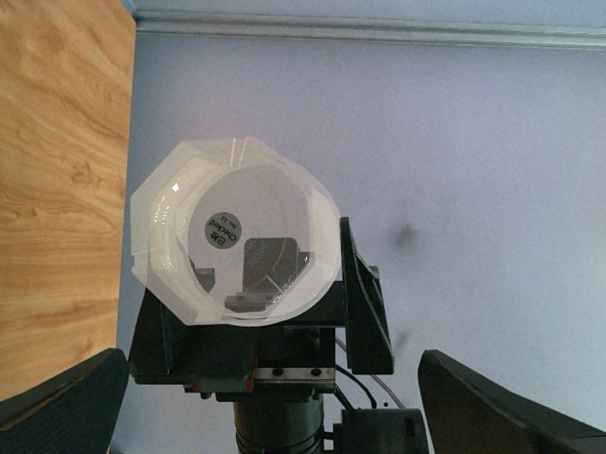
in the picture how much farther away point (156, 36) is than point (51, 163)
About 314mm.
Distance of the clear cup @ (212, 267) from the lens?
About 169mm.
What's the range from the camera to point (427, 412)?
About 138mm.
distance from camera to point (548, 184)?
About 854mm.
